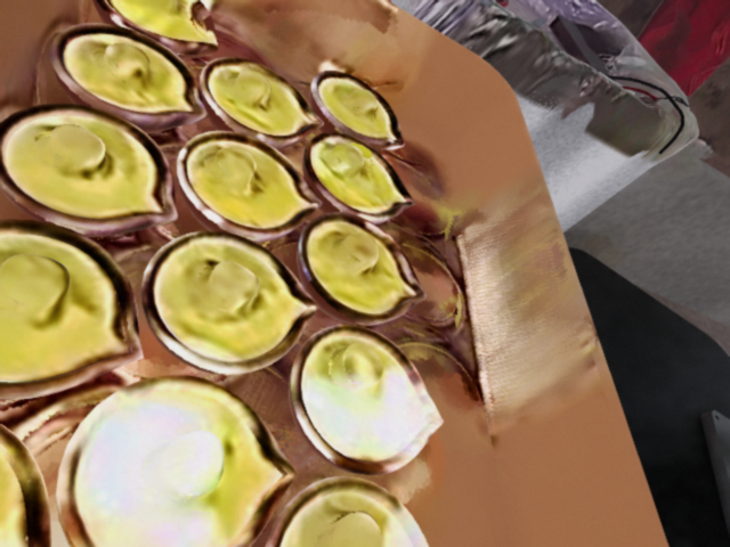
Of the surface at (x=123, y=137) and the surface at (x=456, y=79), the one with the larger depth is the surface at (x=456, y=79).
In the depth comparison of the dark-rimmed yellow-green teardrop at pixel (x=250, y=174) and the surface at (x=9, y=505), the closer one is the surface at (x=9, y=505).
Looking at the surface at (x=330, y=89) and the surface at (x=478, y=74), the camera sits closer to the surface at (x=330, y=89).
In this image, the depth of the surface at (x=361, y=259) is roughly 26.2 cm.
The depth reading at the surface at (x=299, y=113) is 32.0 cm.
